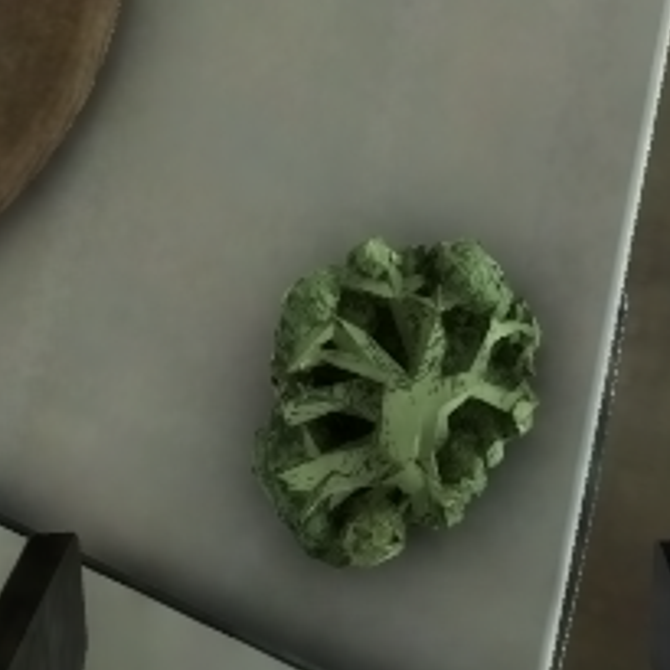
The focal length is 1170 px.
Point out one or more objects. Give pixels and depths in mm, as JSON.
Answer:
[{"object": "green vegetable", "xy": [364, 364], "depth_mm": 224}]

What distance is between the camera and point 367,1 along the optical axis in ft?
0.896

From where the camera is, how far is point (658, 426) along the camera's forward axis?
1.162 metres

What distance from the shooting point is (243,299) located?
0.871 feet

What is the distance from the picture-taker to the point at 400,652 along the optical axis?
9.79 inches

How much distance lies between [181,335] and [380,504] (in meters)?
0.064

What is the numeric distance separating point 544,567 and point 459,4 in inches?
5.08

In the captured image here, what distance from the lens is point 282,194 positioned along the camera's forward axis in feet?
0.880

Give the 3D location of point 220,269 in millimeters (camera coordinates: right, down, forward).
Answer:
(-26, -15, 267)

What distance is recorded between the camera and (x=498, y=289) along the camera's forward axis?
0.226 m

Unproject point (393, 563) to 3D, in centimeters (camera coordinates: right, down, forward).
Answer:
(1.3, 4.8, 25.2)

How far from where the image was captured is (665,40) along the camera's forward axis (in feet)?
0.859

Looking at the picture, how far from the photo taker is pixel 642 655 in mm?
1131
